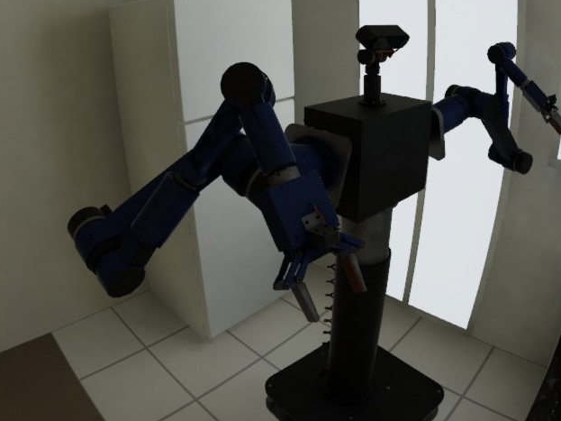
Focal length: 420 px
The camera is separated from point column 396, row 200 by 1.02 meters.
Straight-line distance, point column 293, row 308 to point column 382, row 137: 1.70 meters.
Straight-line distance, point column 405, row 288 to point column 200, row 211: 1.26 meters.
Looking through the camera, point column 185, row 41 is about 1.47 meters away.
distance from point column 200, row 364 to point column 396, row 200 is roughly 1.46 meters
The distance from the camera to point column 382, row 137 comes out to 0.90 meters.
